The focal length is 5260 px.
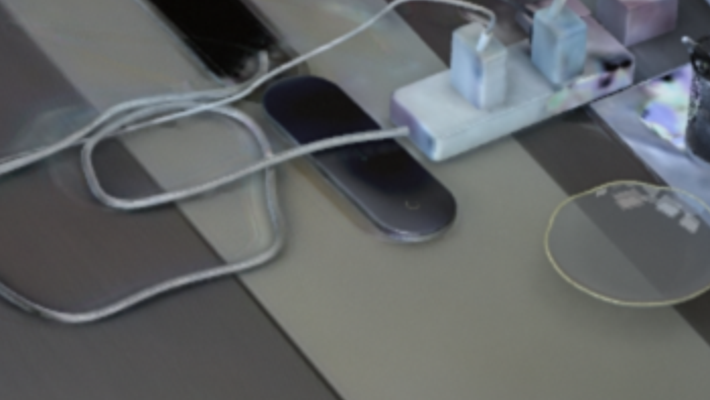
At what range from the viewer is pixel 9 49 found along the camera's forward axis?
4.554 metres

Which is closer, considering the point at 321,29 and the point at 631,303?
the point at 631,303

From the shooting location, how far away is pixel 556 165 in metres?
4.459

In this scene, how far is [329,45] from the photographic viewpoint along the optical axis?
174.58 inches

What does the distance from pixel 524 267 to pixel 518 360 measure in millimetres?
116

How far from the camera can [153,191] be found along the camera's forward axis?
4.416 metres

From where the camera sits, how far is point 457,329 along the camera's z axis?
4296mm

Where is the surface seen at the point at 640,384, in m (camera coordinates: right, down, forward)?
(0.230, 0.149, 4.252)

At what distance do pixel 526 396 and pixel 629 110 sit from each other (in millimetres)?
376

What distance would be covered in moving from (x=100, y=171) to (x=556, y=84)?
1.308 feet

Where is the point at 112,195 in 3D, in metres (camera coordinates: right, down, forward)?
(-0.203, -0.003, 4.410)

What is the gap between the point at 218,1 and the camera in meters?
4.609

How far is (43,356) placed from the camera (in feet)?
13.962

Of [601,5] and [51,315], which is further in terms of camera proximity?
[601,5]

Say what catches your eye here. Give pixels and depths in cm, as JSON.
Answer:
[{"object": "white power strip", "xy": [433, 116], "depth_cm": 445.5}, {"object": "cables", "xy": [175, 104], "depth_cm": 447.9}, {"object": "clear glass dish", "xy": [599, 258], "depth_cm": 436.1}]

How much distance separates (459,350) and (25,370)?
353 millimetres

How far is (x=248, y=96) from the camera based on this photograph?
4511mm
